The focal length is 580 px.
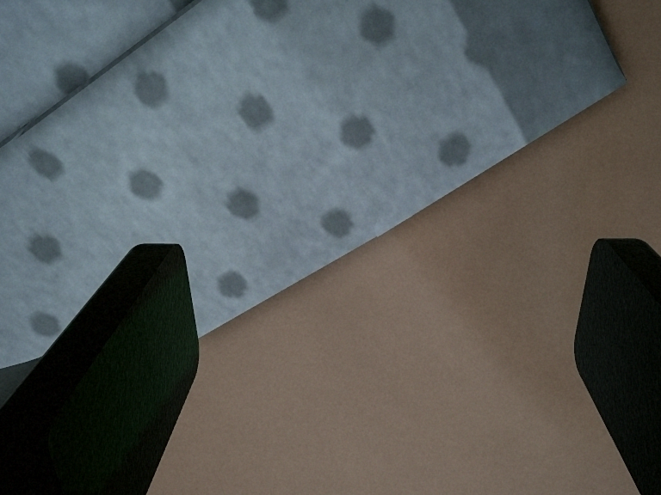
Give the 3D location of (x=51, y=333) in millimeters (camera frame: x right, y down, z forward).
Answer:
(-82, 25, 177)

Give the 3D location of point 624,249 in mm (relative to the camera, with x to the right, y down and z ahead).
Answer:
(38, 0, 72)

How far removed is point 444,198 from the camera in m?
0.16

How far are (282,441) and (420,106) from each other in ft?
0.42

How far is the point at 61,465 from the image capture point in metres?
0.05

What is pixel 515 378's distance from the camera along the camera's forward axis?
0.19 meters

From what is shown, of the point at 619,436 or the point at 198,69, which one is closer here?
the point at 619,436

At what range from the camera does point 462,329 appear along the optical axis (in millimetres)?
183

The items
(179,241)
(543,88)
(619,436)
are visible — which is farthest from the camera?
(179,241)

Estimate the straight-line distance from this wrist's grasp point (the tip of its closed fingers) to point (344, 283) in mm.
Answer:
90

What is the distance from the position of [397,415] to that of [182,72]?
13.2 centimetres

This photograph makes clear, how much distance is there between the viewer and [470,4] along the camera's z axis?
0.434ft

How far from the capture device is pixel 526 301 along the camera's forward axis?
0.18 metres

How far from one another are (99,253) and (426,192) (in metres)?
0.09

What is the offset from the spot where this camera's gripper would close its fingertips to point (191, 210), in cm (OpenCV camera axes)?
(-4.6, -1.6, 6.9)

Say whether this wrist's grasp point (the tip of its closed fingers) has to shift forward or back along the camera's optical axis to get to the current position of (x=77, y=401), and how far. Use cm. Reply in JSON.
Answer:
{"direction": "back", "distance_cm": 3.5}

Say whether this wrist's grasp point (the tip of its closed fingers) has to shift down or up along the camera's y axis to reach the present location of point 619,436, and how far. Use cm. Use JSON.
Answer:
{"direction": "down", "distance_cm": 1.8}

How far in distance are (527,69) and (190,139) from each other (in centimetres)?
8.5

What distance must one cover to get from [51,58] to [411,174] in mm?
93

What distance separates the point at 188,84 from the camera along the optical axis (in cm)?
14.2

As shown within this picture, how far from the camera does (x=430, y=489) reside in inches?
8.57

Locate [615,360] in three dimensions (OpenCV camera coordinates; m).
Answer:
(0.036, 0.014, 0.071)

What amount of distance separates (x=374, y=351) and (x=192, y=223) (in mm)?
72

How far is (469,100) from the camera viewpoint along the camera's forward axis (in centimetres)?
14.1

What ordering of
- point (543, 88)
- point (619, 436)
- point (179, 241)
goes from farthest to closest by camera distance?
point (179, 241), point (543, 88), point (619, 436)

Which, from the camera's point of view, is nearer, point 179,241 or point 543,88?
point 543,88
